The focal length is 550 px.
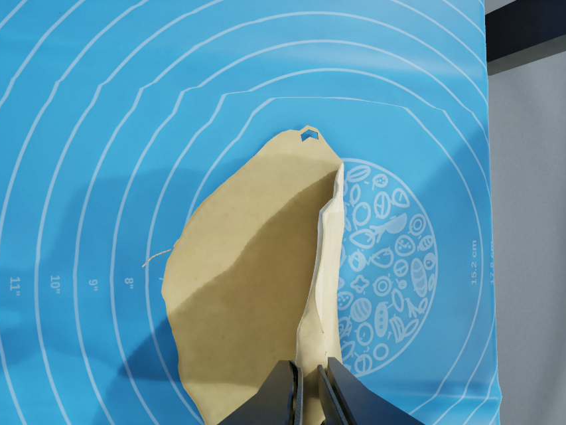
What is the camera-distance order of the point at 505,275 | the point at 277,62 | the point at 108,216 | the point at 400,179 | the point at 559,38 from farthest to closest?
the point at 505,275, the point at 559,38, the point at 400,179, the point at 277,62, the point at 108,216

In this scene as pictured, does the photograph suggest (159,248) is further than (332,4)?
No

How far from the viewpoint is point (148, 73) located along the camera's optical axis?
21.1 centimetres

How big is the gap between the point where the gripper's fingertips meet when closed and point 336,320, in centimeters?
7.3

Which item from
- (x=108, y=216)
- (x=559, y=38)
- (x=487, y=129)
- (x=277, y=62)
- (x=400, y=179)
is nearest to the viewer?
(x=108, y=216)

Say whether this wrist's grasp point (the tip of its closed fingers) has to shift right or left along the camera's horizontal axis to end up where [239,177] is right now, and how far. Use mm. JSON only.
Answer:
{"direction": "left", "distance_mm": 26}

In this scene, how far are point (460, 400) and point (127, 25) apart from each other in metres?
0.225

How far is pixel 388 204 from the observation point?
253 mm

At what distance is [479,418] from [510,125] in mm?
377

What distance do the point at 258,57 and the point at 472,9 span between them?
12.1 cm

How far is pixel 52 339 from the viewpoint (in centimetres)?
19.4

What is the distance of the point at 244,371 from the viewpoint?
0.222 meters

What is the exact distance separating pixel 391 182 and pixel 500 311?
0.368 meters

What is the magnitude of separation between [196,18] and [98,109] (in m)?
0.054

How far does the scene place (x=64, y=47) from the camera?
19.9 centimetres

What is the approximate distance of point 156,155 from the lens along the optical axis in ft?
0.697

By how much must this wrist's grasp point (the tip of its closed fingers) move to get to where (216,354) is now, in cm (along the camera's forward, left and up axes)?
(5.5, 3.4, -0.6)

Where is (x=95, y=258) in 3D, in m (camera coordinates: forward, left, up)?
(0.201, 0.069, -0.017)

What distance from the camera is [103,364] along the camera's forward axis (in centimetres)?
20.2

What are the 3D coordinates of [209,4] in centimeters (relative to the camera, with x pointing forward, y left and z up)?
(22.1, 3.0, 8.4)

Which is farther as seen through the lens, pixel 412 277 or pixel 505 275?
pixel 505 275

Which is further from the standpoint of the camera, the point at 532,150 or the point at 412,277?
the point at 532,150

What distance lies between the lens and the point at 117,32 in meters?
0.206

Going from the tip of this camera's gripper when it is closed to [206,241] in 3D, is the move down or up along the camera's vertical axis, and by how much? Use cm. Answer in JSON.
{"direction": "up", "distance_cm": 3.9}

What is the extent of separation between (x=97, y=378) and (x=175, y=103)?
0.108 meters

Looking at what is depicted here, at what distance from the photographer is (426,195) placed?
261 millimetres

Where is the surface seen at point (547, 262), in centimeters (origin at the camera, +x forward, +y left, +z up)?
(58.0, -28.3, -5.4)
